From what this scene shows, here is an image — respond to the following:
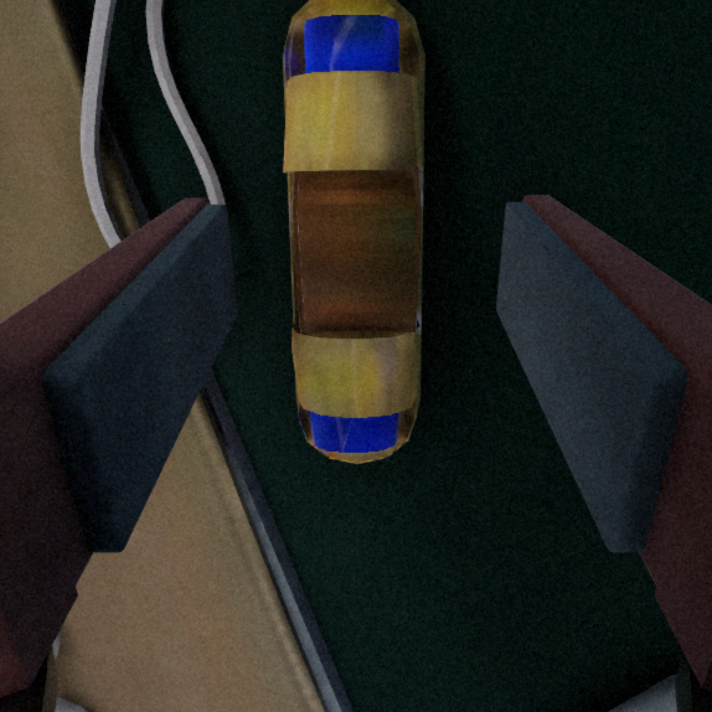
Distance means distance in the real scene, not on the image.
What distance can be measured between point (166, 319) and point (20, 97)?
0.275 feet

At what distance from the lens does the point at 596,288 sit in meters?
0.066

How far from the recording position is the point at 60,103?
0.125 m

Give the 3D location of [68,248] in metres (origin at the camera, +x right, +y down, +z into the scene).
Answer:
(-0.061, -0.023, 0.132)

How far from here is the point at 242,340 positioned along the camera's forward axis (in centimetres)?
14.7

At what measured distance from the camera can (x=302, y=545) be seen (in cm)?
16.1

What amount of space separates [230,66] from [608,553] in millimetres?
147

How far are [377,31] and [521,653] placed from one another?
154mm

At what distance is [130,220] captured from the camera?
0.131 m

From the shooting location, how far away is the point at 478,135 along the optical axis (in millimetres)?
135

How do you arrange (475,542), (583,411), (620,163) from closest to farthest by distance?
(583,411)
(620,163)
(475,542)

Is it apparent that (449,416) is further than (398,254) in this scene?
Yes

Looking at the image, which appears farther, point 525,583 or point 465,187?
point 525,583

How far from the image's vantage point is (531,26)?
12.9cm

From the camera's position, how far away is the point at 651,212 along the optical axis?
0.454ft

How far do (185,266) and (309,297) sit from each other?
0.030 metres

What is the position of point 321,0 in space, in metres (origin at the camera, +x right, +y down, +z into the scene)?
(-0.006, -0.059, 0.105)

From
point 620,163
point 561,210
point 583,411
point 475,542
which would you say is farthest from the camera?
point 475,542

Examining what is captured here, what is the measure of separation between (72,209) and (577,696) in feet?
0.581

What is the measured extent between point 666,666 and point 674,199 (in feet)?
0.405

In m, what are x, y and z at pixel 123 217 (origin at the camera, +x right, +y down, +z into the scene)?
(-0.048, -0.029, 0.131)

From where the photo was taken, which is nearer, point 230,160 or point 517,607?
point 230,160

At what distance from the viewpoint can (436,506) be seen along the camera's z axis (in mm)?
157
